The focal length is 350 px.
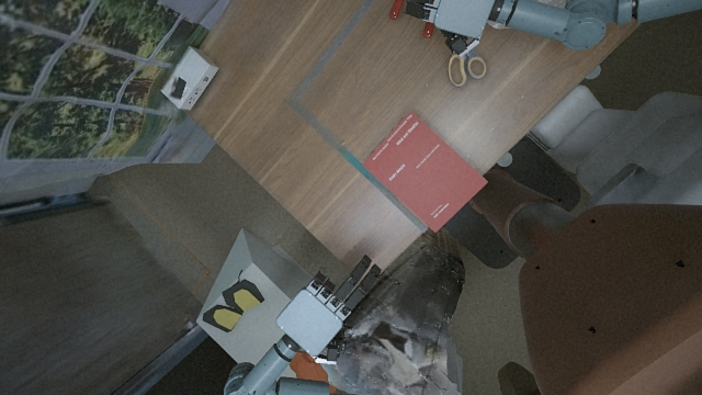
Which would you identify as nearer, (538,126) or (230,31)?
(230,31)

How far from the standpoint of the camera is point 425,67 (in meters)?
0.798

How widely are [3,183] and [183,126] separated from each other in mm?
490

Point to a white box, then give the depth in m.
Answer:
[189, 66], 0.857 m

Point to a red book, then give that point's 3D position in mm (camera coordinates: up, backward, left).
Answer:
(444, 184), at (29, -801, -216)

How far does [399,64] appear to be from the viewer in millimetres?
807

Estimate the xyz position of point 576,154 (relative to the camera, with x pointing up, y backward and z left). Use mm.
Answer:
(136, -1092, -707)

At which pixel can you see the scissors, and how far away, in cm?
(473, 56), 76.4 cm

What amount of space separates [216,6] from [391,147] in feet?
1.779

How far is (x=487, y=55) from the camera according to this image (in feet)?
2.524

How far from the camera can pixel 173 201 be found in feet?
6.510

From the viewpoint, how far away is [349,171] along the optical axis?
2.865 ft

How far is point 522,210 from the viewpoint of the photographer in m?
0.815

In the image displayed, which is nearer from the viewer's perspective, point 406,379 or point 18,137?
point 18,137

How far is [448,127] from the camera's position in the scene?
2.660 ft

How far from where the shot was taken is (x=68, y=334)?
4.720 ft

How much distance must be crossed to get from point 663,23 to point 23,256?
2846 mm

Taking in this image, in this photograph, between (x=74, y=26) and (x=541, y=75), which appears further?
(x=541, y=75)

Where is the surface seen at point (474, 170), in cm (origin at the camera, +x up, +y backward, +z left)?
(6.0, -78.3, -27.8)

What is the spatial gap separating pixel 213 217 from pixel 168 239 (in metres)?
0.334
